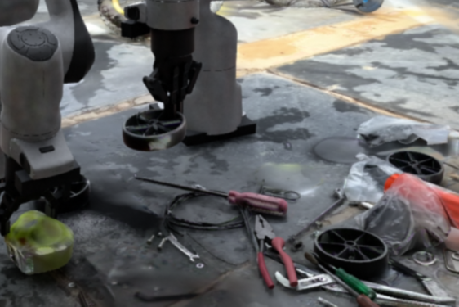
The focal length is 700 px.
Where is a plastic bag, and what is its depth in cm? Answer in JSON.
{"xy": [389, 132], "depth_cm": 147.5}
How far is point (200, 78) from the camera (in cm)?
148.8
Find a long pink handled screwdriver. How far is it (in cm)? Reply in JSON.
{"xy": [275, 205], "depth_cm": 121.9}
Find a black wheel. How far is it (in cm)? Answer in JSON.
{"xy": [142, 129], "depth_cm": 119.7}
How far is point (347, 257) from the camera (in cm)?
109.1
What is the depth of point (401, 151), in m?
1.40
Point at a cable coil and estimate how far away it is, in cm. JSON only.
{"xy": [251, 232], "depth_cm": 117.1}
